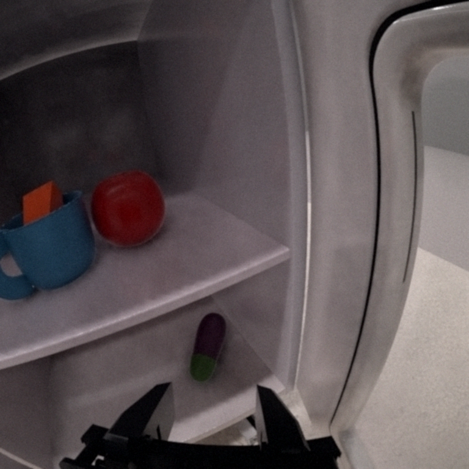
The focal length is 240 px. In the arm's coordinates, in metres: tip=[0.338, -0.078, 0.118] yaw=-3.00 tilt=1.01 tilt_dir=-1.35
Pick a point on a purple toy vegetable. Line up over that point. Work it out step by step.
Purple toy vegetable: pixel (214, 337)
Spot straight below the gripper: (245, 458)
Gap right in the picture ≈ -0.015 m
Gap up in the picture ≈ 0.091 m
Picture right, in the arm's axes = (cos(yaw), sin(yaw)) = (cos(-3.00), sin(-3.00)) = (-0.990, -0.141)
Picture up, in the arm's axes = (-sin(yaw), cos(yaw)) = (0.141, -0.990)
Move = gap right · picture right + gap up · picture up = -0.015 · (-0.990, -0.141) + 0.091 · (0.141, -0.990) = (0.028, -0.088) m
New position = tip + move = (0.338, -0.078) + (0.028, -0.088) = (0.366, -0.166) m
Distance to move = √(0.028² + (-0.088)²) = 0.092 m
Already lined up (within 0.02 m)? 0.092 ≥ 0.02, so no
